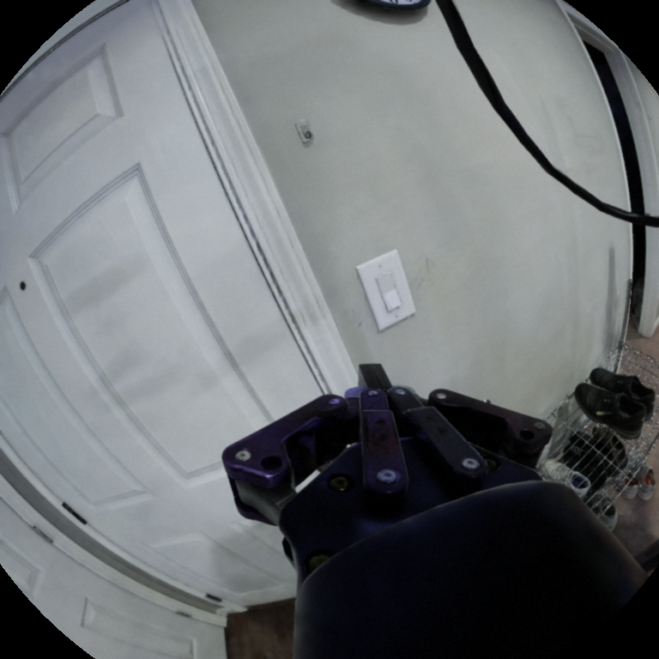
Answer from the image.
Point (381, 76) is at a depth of 33.9 cm.
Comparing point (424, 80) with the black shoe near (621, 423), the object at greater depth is the black shoe near (621, 423).
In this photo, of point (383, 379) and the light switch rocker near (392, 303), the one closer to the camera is point (383, 379).
